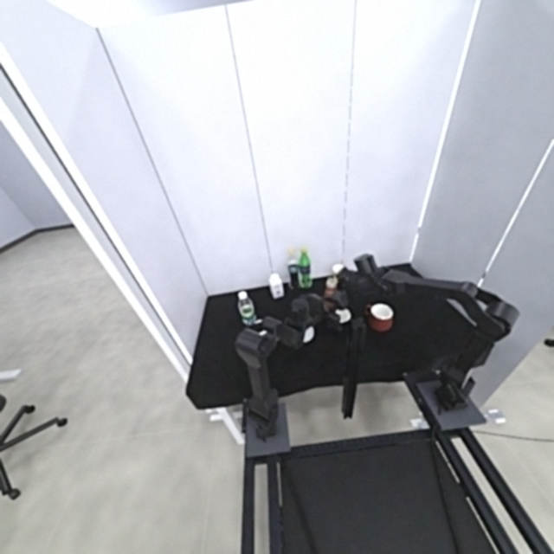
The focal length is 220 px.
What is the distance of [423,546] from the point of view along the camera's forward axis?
54.1 cm

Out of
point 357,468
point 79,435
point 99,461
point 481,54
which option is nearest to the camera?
point 357,468

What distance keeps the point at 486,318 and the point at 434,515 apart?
53.2 cm

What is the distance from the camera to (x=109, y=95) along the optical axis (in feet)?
2.340

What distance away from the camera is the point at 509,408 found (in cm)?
132.0

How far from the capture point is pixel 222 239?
114.3cm

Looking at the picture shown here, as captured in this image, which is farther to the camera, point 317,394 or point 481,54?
point 317,394

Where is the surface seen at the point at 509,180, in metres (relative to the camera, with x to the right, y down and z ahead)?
(0.774, -0.321, 0.748)

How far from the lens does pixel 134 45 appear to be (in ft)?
2.378

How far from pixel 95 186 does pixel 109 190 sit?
0.165ft

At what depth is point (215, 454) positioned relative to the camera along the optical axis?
4.343 ft

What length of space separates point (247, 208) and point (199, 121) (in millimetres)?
370

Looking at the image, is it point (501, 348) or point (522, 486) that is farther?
point (522, 486)

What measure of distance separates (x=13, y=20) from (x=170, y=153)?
46.8cm

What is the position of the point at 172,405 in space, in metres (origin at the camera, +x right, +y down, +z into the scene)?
(-0.739, 0.911, 1.592)

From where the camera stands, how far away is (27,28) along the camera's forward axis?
0.477 meters

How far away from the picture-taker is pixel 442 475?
24.98 inches
